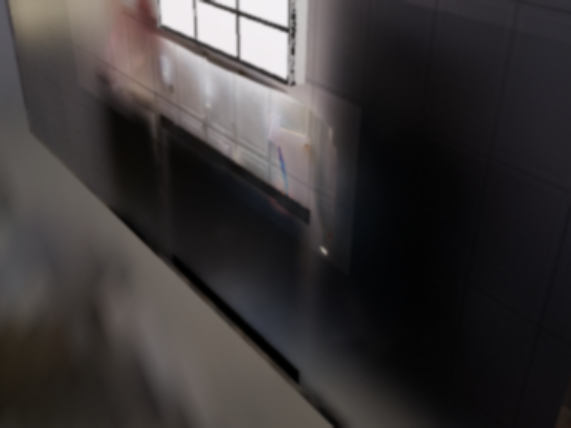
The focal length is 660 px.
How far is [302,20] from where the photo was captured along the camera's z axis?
221.8cm

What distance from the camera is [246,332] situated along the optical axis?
130.47 inches

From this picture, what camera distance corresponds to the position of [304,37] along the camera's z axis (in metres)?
2.25

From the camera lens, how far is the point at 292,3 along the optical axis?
7.105ft

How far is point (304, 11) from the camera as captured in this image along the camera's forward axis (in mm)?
2207

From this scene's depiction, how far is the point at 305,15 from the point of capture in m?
2.22

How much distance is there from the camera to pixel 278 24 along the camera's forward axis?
225.7 centimetres

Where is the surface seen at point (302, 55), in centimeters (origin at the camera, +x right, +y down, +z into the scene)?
(5.9, -54.7, 228.1)

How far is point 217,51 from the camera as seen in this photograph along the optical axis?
2.63 m

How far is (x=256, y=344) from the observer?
3256mm
